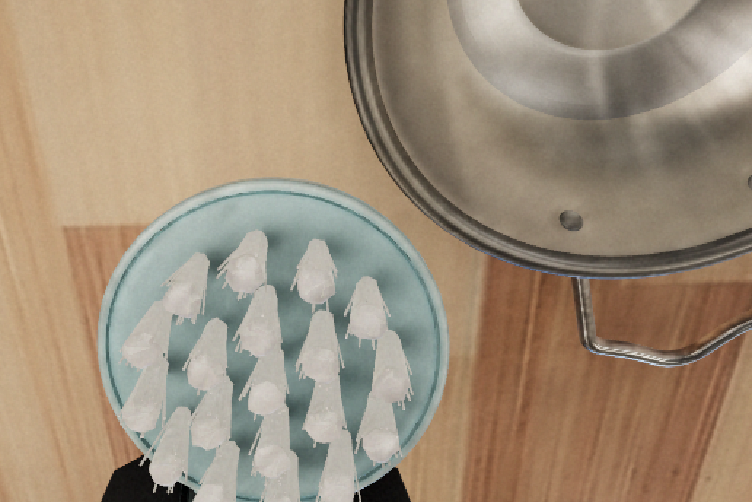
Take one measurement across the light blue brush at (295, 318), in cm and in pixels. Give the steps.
Physical span ≈ 3.8 cm
Edges: (154, 479), (386, 216)
Span in the image = √((386 − 154)² + (479 − 216)²) = 351 px
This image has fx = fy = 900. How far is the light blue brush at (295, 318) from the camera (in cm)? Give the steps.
Depth = focal length × physical span ÷ span in the image = 900 × 3.8 ÷ 351 = 9.7 cm
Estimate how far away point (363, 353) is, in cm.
10.5
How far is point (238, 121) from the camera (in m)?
0.178
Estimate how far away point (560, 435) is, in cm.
22.6
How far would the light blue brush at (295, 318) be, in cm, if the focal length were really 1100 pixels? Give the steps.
Depth = focal length × physical span ÷ span in the image = 1100 × 3.8 ÷ 351 = 11.9 cm
